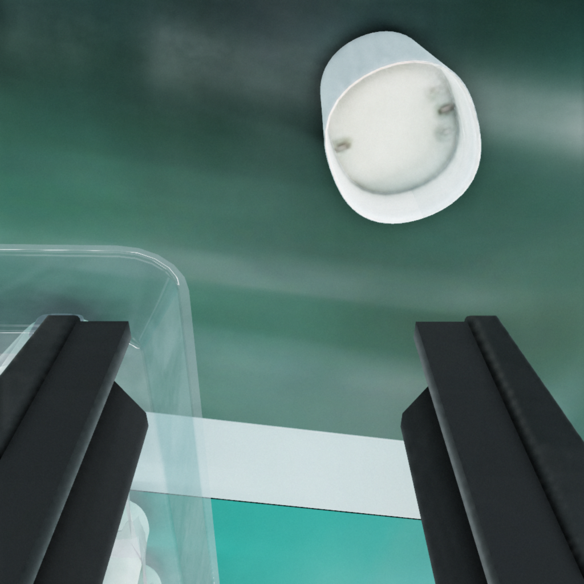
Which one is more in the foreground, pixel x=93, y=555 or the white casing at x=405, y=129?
Pixel x=93, y=555
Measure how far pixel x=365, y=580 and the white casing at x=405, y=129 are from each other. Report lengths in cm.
Approx. 20.3 cm
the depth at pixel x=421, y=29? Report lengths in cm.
Approx. 12.3 cm
